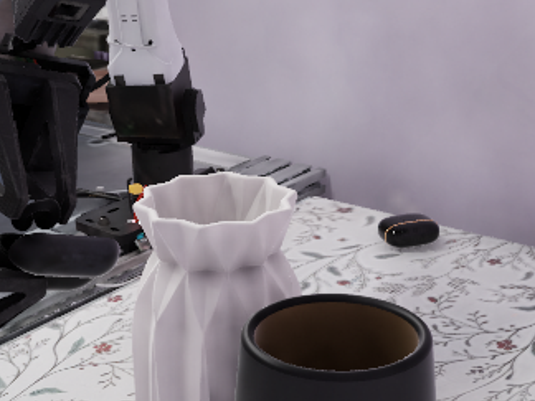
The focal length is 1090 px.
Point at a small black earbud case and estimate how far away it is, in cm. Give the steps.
Position in the image: (400, 226)
Edges: (378, 230), (439, 230)
Span in pixels = 439 - 378 = 61 px
Real span ≈ 5.6 cm
Depth = focal length * real span / span in pixels = 1090 * 5.6 / 61 = 100.1 cm
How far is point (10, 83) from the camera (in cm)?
60.0
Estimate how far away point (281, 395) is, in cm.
39.2
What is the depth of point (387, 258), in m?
1.007
